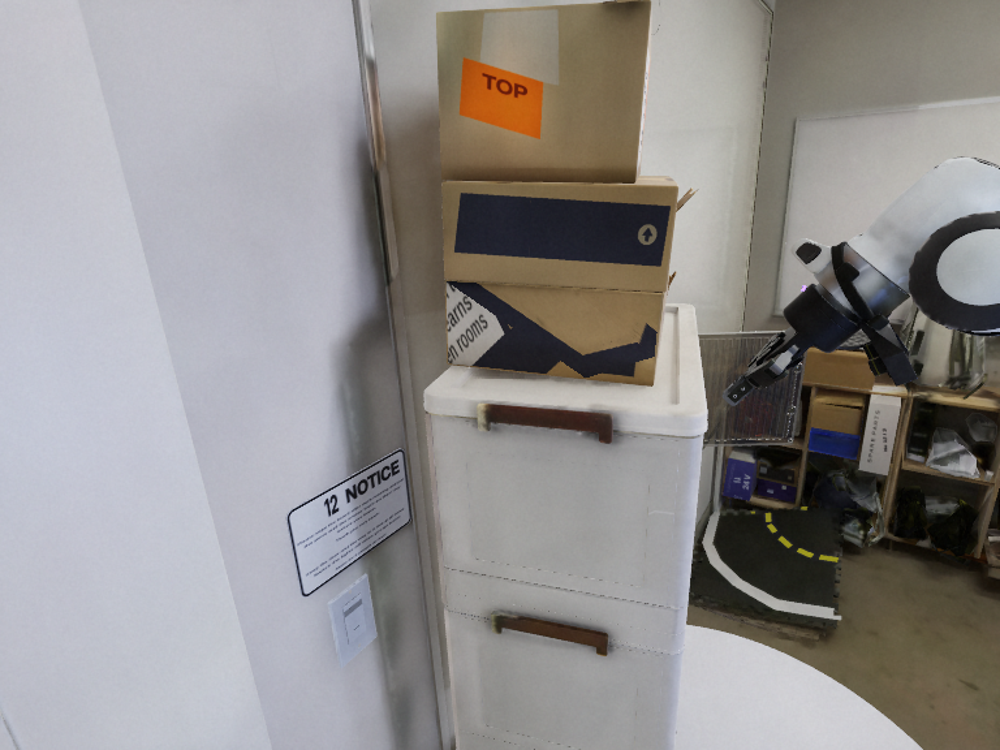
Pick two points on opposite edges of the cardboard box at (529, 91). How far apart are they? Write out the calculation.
Physical size ≈ 21.5 cm
Edges: (438, 91), (646, 91)
Size in pixels = 646 - 438 = 208 px
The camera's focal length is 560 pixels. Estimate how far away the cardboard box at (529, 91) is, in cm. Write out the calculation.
Depth = focal length * physical size / size in pixels = 560 * 21.5 / 208 = 57.9 cm
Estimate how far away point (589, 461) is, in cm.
56.1
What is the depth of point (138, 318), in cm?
38.5
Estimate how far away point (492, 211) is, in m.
0.592
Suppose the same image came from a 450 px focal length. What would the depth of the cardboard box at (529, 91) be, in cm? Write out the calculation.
Depth = focal length * physical size / size in pixels = 450 * 21.5 / 208 = 46.5 cm
